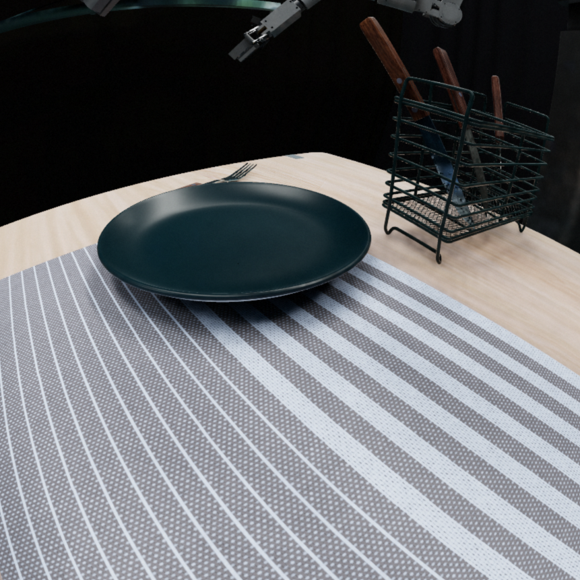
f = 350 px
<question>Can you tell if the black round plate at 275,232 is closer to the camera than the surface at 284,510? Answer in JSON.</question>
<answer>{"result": false}</answer>
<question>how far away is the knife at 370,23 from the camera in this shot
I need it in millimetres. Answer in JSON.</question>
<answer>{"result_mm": 227}</answer>
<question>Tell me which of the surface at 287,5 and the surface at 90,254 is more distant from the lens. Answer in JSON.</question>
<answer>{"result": "surface at 287,5"}</answer>
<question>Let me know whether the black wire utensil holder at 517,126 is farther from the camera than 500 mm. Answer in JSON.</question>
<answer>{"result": false}</answer>
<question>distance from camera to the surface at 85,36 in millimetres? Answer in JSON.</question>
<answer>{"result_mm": 867}</answer>
